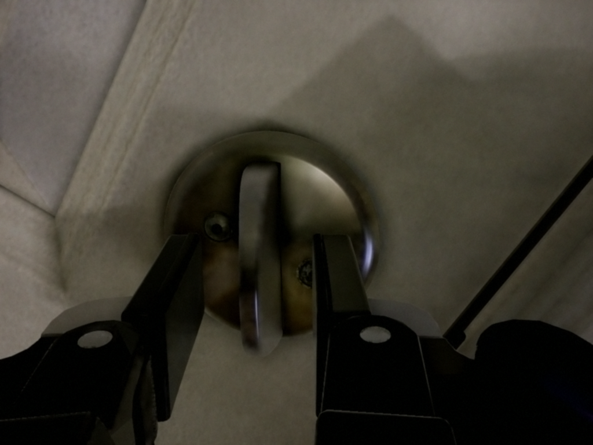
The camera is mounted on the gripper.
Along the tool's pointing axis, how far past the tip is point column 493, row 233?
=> 2.5 cm
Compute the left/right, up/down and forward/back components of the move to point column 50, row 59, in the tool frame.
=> left by 6.2 cm / up by 4.5 cm / forward by 4.5 cm
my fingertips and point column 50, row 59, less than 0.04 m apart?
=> no
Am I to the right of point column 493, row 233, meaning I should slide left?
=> no
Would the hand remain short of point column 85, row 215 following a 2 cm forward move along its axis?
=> yes
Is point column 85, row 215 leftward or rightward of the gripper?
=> left
